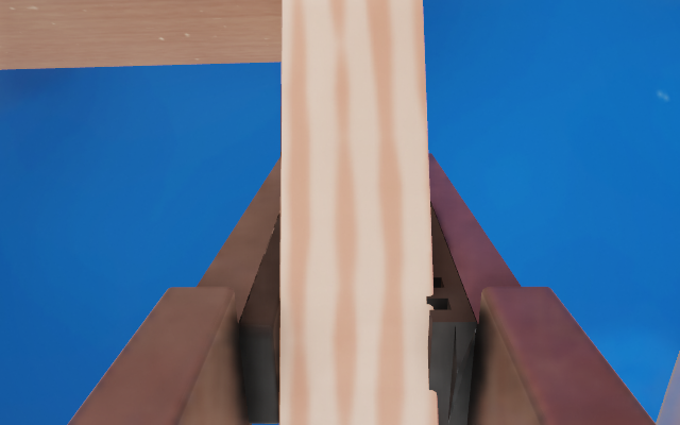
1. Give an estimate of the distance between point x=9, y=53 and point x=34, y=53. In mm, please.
10 millimeters
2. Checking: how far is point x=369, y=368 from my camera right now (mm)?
49 millimeters
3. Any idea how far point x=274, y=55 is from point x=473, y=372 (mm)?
176 millimeters
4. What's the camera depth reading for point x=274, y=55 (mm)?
201 millimeters
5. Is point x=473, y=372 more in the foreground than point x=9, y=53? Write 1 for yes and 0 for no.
1
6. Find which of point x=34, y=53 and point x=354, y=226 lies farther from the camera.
Point x=34, y=53
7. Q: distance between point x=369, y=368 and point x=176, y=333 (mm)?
19 millimeters
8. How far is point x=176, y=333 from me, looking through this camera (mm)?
38 millimeters
